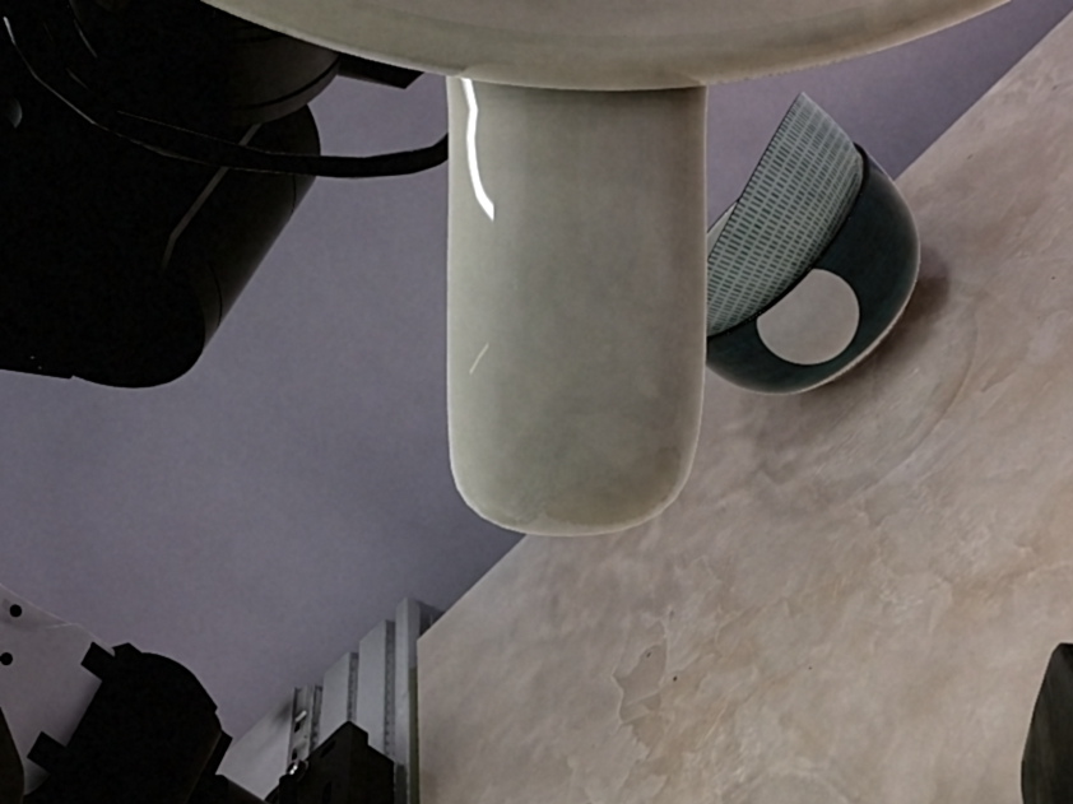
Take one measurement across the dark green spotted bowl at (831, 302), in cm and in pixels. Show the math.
Actual span ≈ 10.1 cm
Opposite edges: (757, 392), (903, 196)
Span in the image = √((903 - 757)² + (392 - 196)²) = 244 px
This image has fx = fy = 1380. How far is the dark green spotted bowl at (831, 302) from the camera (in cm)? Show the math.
Depth = focal length · actual span / span in the image = 1380 · 10.1 / 244 = 57.1 cm
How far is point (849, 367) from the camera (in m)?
0.571
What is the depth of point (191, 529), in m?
0.759
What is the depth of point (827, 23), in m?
0.068
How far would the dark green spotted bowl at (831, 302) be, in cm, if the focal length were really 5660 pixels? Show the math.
Depth = focal length · actual span / span in the image = 5660 · 10.1 / 244 = 234.3 cm
